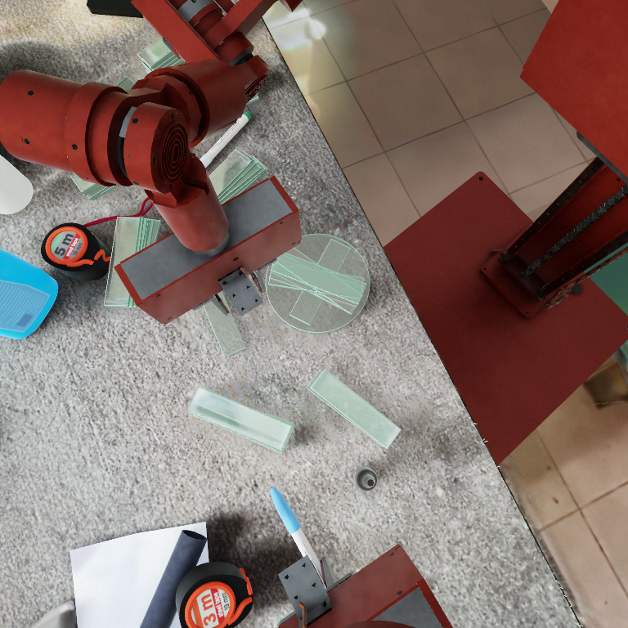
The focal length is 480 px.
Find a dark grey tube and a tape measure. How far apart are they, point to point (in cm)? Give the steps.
Dark grey tube: pixel (183, 549), depth ≈ 53.5 cm
Tape measure: pixel (208, 589), depth ≈ 50.4 cm
Difference in the image plane ≈ 4.5 cm
Depth difference = 53.5 − 50.4 = 3.1 cm
Distance = √(difference in the image plane² + depth difference²) = √(4.5² + 3.1²) = 5.5 cm
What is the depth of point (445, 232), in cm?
124.1
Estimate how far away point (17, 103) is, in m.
0.274
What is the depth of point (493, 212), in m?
1.261
